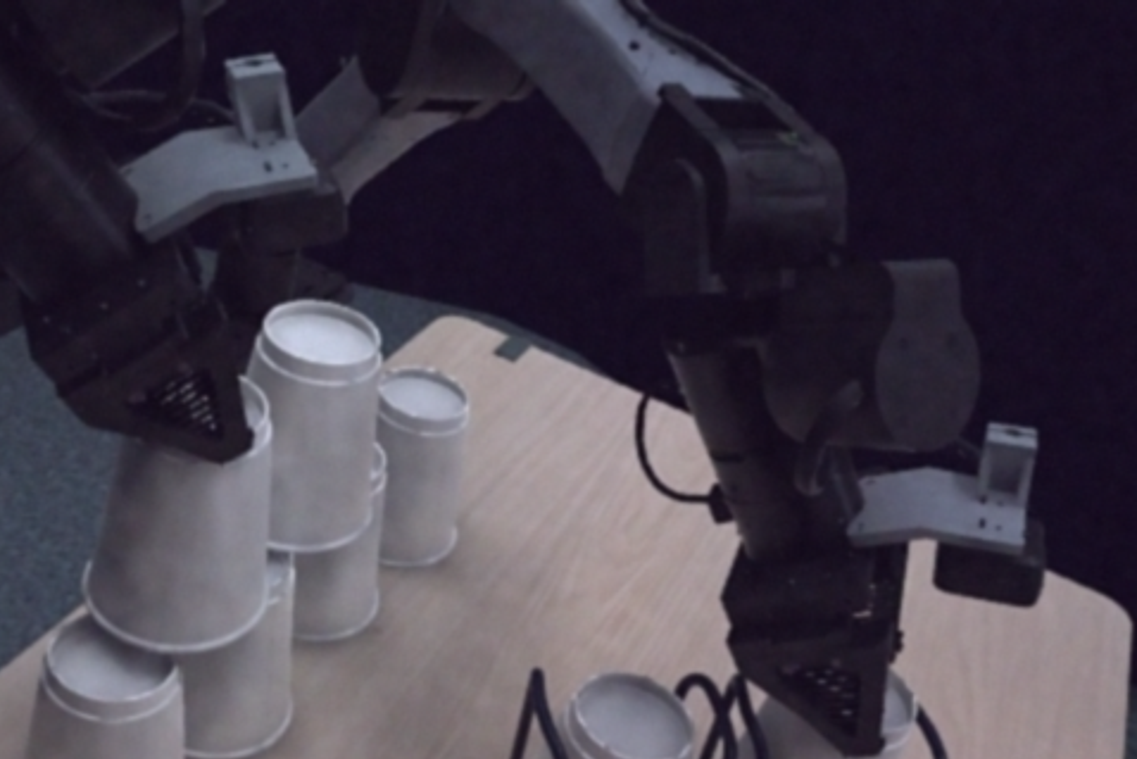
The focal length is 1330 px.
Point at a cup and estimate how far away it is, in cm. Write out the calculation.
Position in the image: (172, 572)
Edge pixels: (102, 513), (268, 516)
Span in the image = √((268 − 102)² + (516 − 513)²) = 166 px
Physical span ≈ 7.3 cm
Depth = focal length × physical span / span in the image = 1330 × 7.3 / 166 = 58.5 cm
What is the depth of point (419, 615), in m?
0.841
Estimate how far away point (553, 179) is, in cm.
237.3
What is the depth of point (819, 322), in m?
0.515
